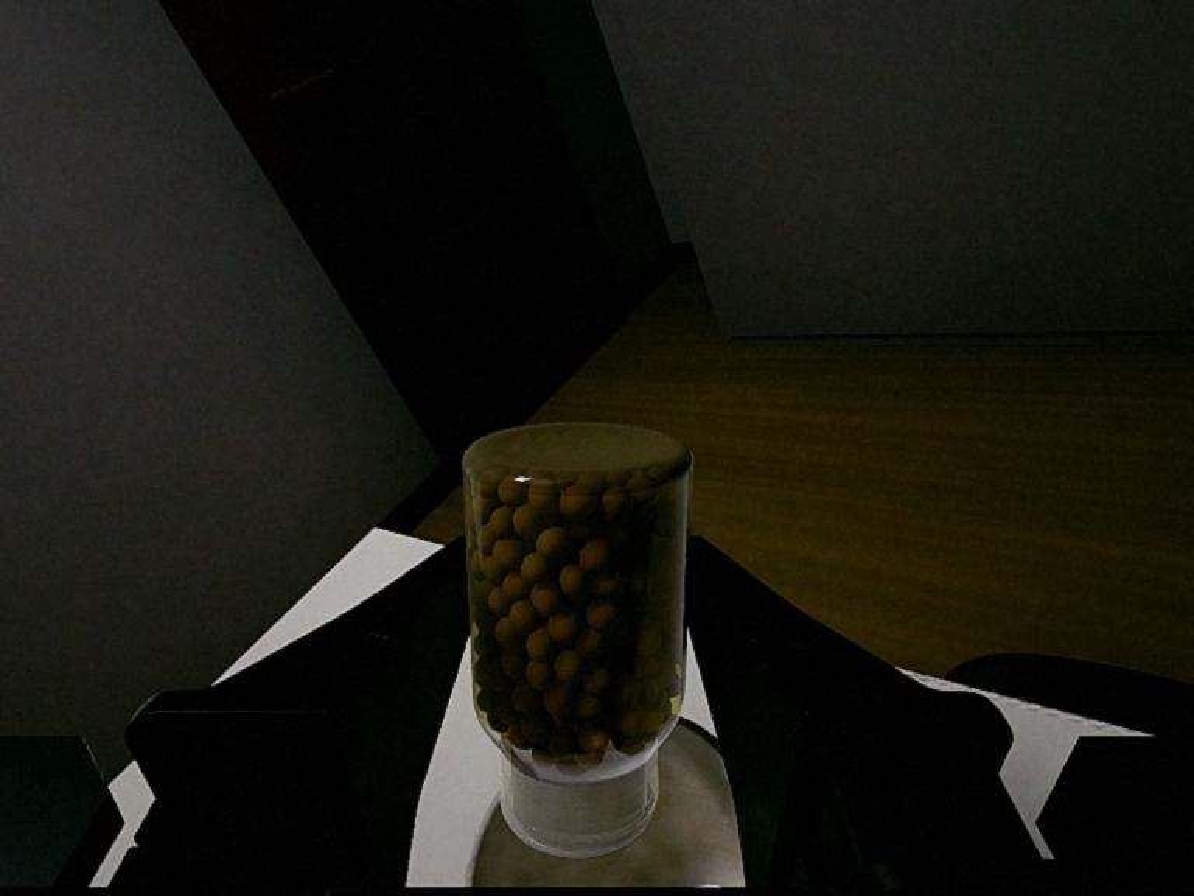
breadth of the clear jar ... 4.4 cm
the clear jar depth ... 12.8 cm
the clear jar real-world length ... 9.3 cm
